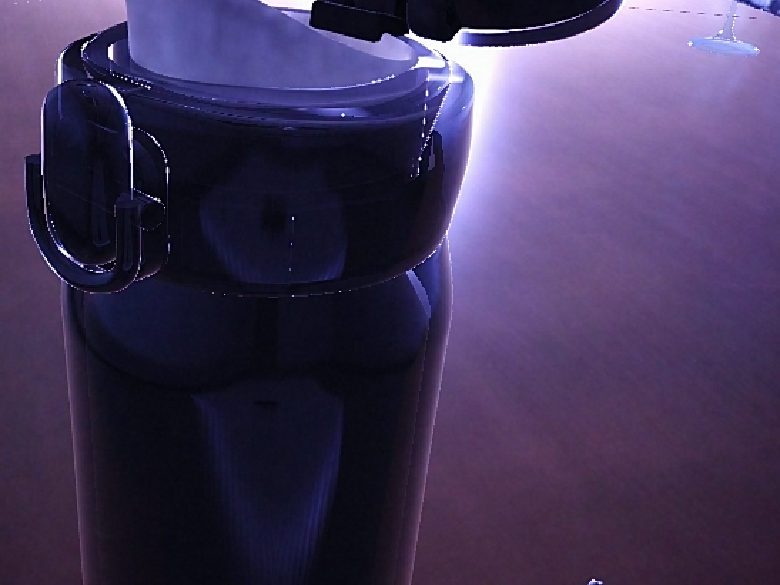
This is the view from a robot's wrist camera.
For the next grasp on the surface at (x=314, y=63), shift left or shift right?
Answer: Right.
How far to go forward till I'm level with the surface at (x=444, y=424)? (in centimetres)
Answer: ~24.2 cm.
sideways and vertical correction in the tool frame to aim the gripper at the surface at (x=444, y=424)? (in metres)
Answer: Right: 0.066 m; down: 0.160 m.
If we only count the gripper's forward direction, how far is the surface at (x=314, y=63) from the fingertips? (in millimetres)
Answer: ~42 mm.
